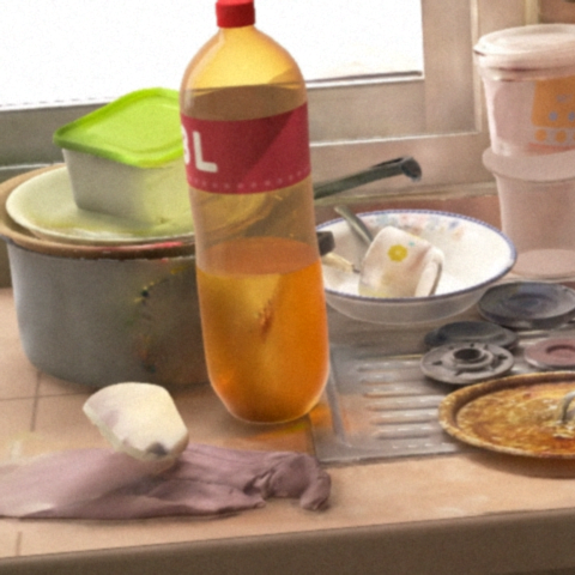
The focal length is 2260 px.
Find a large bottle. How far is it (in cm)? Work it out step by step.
Location: (253, 151)
Edges: (235, 27), (275, 422)
Apparent span = √((275 - 235)² + (422 - 27)²) = 397 px
Real span ≈ 33.2 cm
Distance = focal length · real span / apparent span = 2260 · 33.2 / 397 = 189.0 cm
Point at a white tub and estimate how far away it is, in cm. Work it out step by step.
Location: (551, 126)
Edges: (540, 80), (546, 154)
Apparent span = √((546 - 540)² + (154 - 80)²) = 74 px
Real span ≈ 7.4 cm
Distance = focal length · real span / apparent span = 2260 · 7.4 / 74 = 226.0 cm
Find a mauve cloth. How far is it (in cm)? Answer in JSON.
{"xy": [198, 473], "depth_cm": 179.0}
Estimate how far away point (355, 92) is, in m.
2.35
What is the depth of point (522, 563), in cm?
172.7
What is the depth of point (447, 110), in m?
2.37
